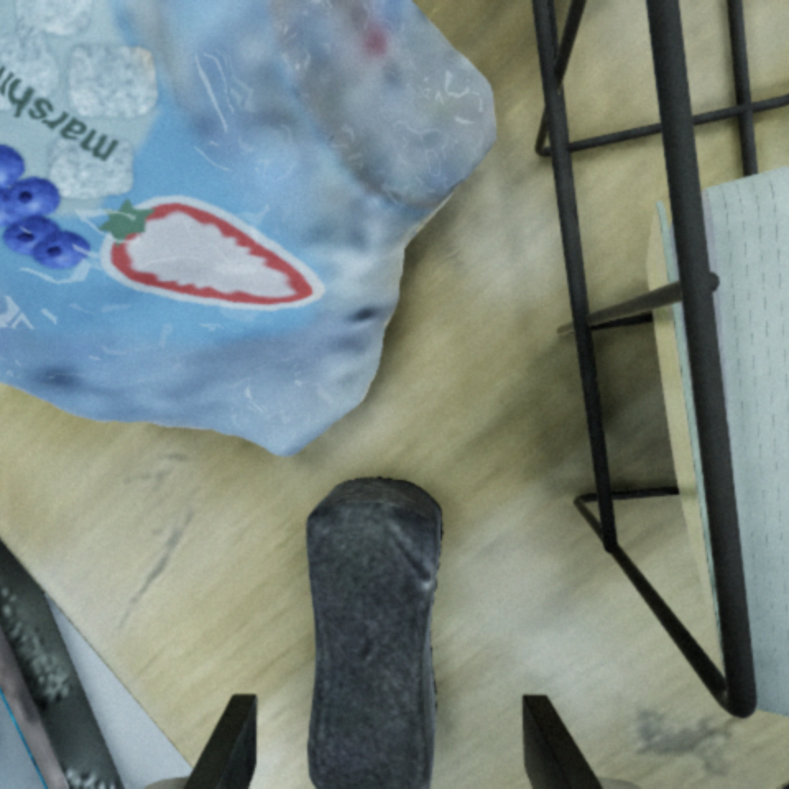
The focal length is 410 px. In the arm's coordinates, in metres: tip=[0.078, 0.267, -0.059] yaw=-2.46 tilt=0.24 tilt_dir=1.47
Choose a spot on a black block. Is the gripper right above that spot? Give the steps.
Black block: at (377, 530)
Going straight down, the gripper lands at: (397, 654)
Error right in the picture ≈ -0.008 m
Error up in the picture ≈ 0.049 m
Picture right, in the arm's axes = (cos(yaw), sin(yaw)) = (cos(-2.46), sin(-2.46)) = (-0.777, -0.630)
Picture up, in the arm's axes = (-sin(yaw), cos(yaw)) = (0.630, -0.777)
Move = error right × picture right + error up × picture up = -0.008 × (-0.777, -0.630) + 0.049 × (0.630, -0.777) = (0.037, -0.033) m
Target = tip + move = (0.078, 0.267) + (0.037, -0.033) = (0.115, 0.234) m
Length of the move = √(0.037² + (-0.033)²) = 0.050 m
Lined up (within 0.02 m)? 0.050 ≥ 0.02, so no
